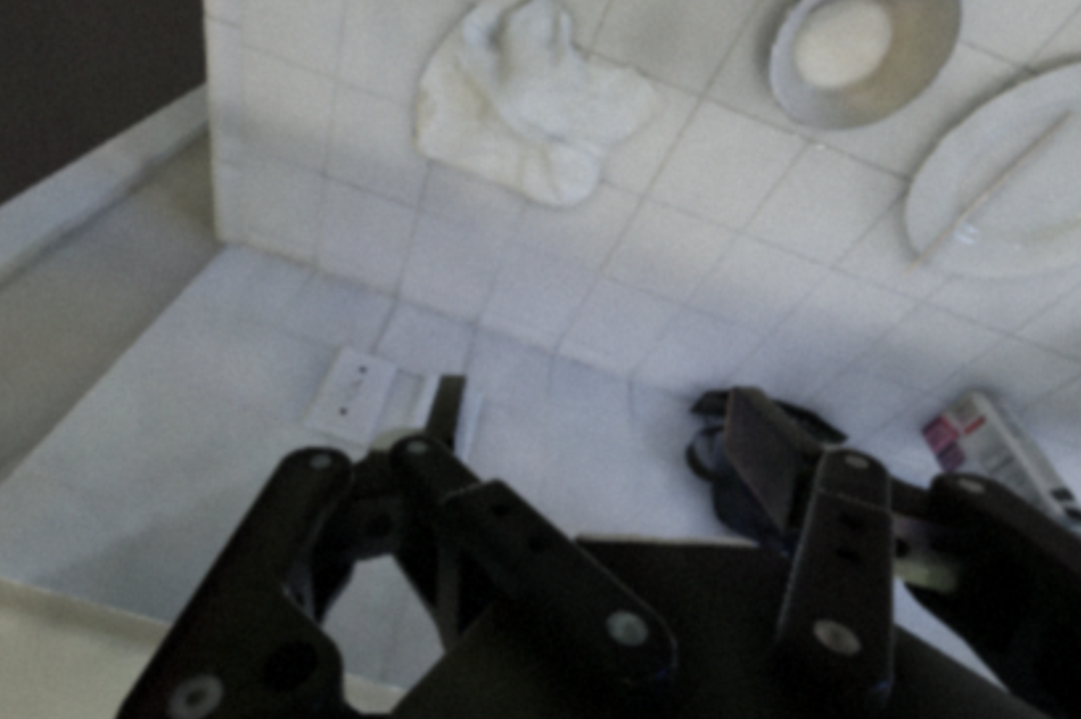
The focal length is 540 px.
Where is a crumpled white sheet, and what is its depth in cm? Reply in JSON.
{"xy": [521, 114], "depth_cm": 51.0}
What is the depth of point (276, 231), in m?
0.675
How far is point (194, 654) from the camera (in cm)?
6.6
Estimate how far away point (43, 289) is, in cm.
57.0
